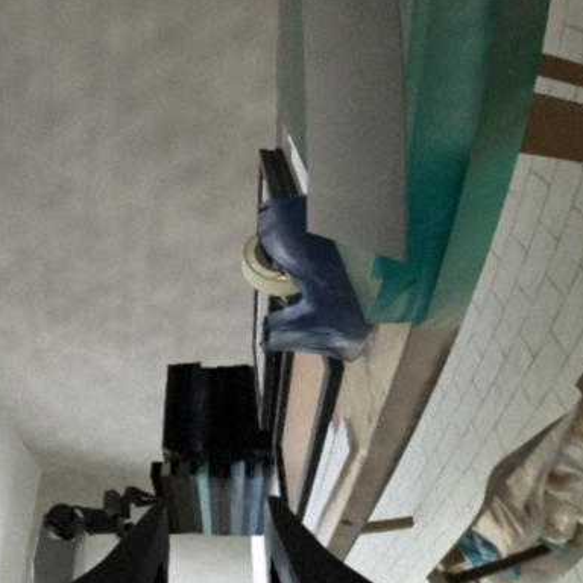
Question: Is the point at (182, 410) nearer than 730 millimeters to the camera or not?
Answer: nope

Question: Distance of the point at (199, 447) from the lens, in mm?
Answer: 1208 millimeters

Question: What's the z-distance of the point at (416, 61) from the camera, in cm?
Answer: 22.4 centimeters

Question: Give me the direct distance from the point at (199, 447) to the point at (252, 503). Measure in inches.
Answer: 9.7 inches

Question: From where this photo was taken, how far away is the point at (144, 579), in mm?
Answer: 71 millimeters

